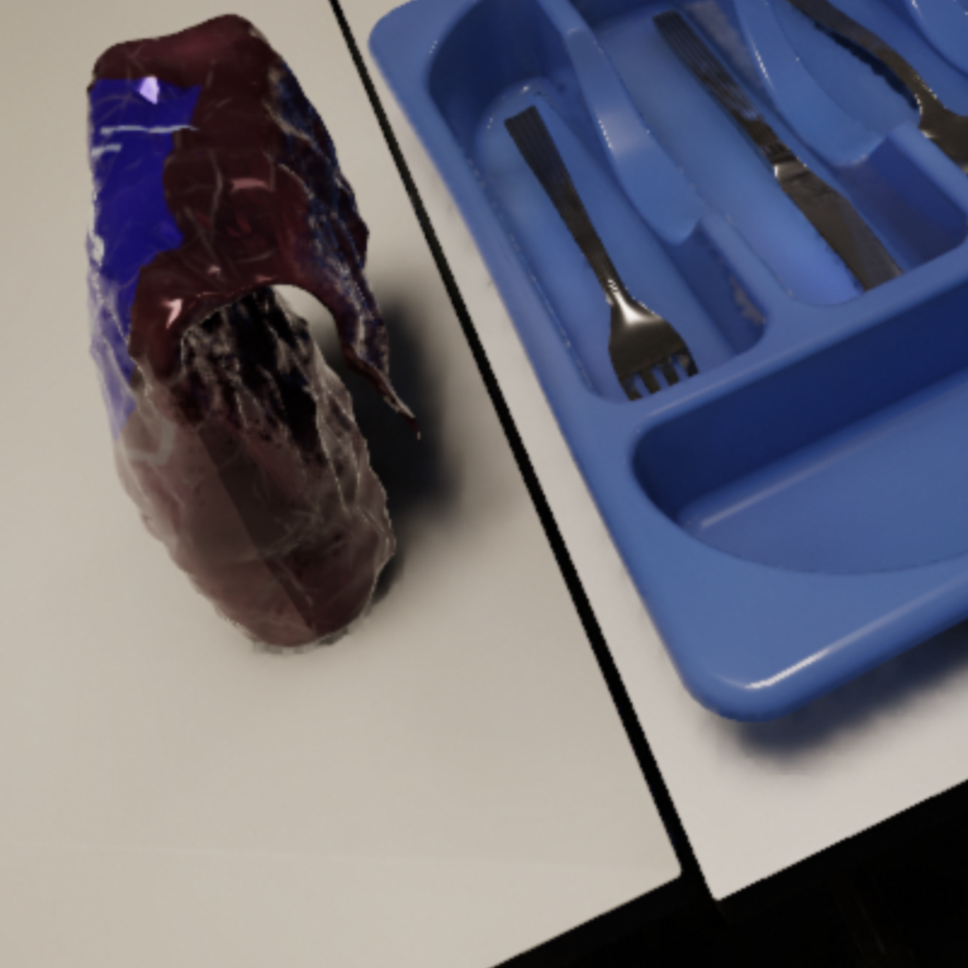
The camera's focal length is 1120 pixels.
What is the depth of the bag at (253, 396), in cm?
31.4
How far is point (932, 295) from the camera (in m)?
0.32
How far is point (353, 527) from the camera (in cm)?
32.6
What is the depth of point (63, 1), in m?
0.63
